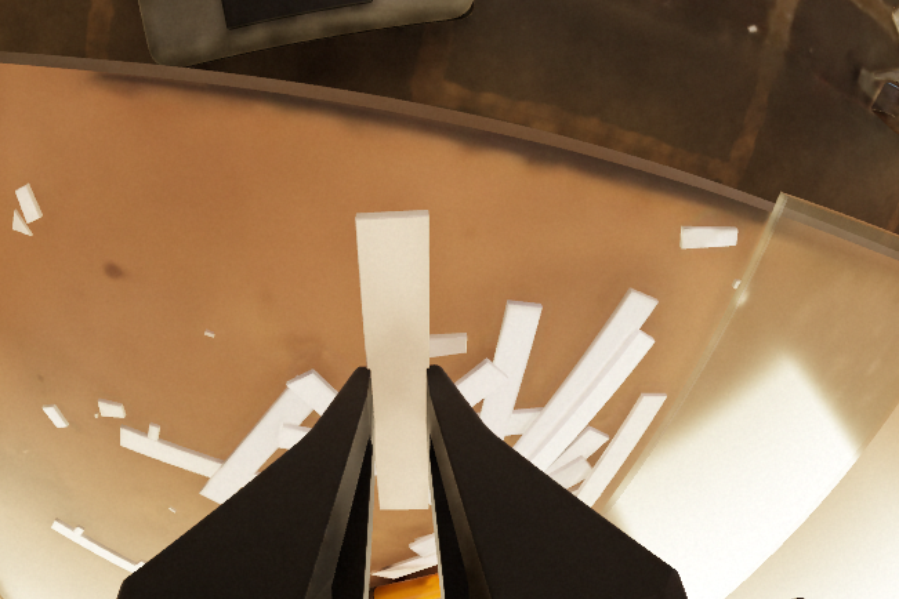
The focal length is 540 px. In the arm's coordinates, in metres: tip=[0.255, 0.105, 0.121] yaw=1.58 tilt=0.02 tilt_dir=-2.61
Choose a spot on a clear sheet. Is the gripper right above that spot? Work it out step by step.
Clear sheet: pixel (856, 294)
Spot straight below the gripper: (398, 269)
Offset right in the picture ≈ 0.187 m
Offset up in the picture ≈ -0.018 m
Picture right, in the arm's axes = (cos(yaw), sin(yaw)) = (cos(1.58), sin(1.58)) = (-0.009, 1.000)
Picture up, in the arm's axes = (-sin(yaw), cos(yaw)) = (-1.000, -0.009)
Move = offset right * picture right + offset up * picture up = 0.187 * (-0.009, 1.000) + (-0.018) * (-1.000, -0.009) = (0.016, 0.187) m
New position = tip + move = (0.255, 0.105) + (0.016, 0.187) = (0.271, 0.292) m
Distance to move = sqrt(0.016^2 + 0.187^2) = 0.188 m
Lined up (within 0.02 m)? 0.188 >= 0.02, so no
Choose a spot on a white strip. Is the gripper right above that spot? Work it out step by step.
White strip: pixel (600, 385)
Spot straight below the gripper: (398, 269)
Offset right in the picture ≈ 0.070 m
Offset up in the picture ≈ -0.046 m
Picture right, in the arm's axes = (cos(yaw), sin(yaw)) = (cos(1.58), sin(1.58)) = (-0.009, 1.000)
Picture up, in the arm's axes = (-sin(yaw), cos(yaw)) = (-1.000, -0.009)
Move = offset right * picture right + offset up * picture up = 0.070 * (-0.009, 1.000) + (-0.046) * (-1.000, -0.009) = (0.045, 0.070) m
New position = tip + move = (0.255, 0.105) + (0.045, 0.070) = (0.300, 0.175) m
Distance to move = sqrt(0.045^2 + 0.070^2) = 0.083 m
Lined up (within 0.02 m)? 0.083 >= 0.02, so no
